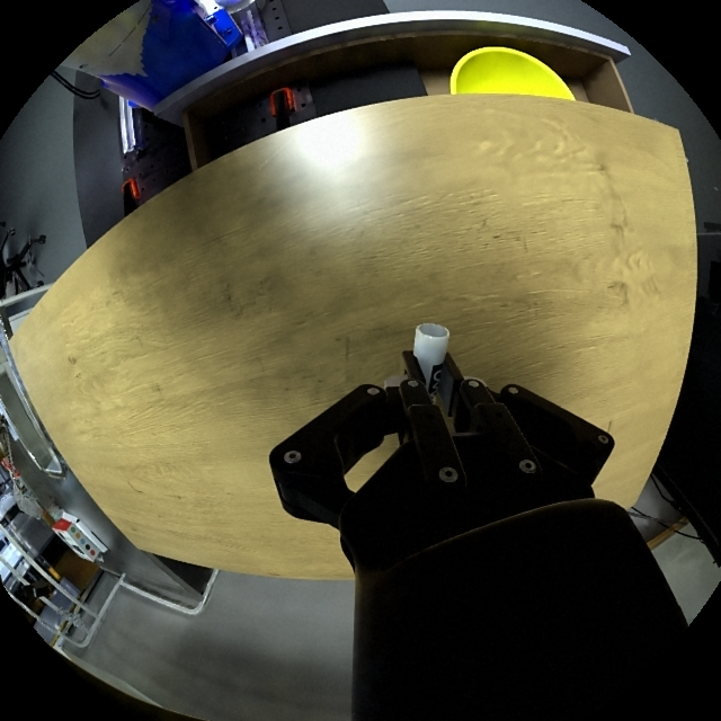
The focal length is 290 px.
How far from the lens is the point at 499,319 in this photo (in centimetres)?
23.7

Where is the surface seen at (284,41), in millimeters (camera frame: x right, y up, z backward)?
(-78, 327, -160)

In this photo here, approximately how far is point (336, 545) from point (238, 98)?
633 mm

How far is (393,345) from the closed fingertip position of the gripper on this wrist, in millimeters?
85

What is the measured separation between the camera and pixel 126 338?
0.884ft

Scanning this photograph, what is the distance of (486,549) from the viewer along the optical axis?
0.036m

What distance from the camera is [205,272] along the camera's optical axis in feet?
0.774

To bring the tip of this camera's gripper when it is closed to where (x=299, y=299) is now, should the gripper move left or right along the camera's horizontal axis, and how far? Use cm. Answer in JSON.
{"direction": "left", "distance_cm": 9.1}

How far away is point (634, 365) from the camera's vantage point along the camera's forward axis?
0.791 feet

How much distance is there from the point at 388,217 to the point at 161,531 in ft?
2.302

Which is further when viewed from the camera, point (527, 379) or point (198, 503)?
point (198, 503)

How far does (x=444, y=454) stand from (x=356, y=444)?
5.2cm

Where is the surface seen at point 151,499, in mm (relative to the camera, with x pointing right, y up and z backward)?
(-387, -258, -399)

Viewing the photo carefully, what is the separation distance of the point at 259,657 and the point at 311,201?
1.075 meters

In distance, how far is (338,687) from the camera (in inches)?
15.76

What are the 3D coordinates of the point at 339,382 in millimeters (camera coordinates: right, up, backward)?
(-20, -21, -271)

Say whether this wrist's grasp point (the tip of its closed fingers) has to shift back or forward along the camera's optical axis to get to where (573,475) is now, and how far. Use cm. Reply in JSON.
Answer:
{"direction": "back", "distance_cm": 9.9}

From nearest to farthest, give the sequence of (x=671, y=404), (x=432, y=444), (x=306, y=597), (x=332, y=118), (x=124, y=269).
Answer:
(x=432, y=444) → (x=332, y=118) → (x=124, y=269) → (x=671, y=404) → (x=306, y=597)

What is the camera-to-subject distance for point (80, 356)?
287 millimetres

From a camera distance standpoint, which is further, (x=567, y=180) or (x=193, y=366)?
(x=193, y=366)

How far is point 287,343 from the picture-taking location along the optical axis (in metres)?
0.259

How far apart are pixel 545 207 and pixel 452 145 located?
0.097 meters

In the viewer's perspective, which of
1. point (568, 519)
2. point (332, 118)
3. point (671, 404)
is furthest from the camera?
point (671, 404)

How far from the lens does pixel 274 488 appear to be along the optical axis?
0.340 meters

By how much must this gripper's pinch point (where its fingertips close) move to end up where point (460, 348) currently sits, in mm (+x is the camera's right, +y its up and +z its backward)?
(51, 14, -79)

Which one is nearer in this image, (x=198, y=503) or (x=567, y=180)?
(x=567, y=180)
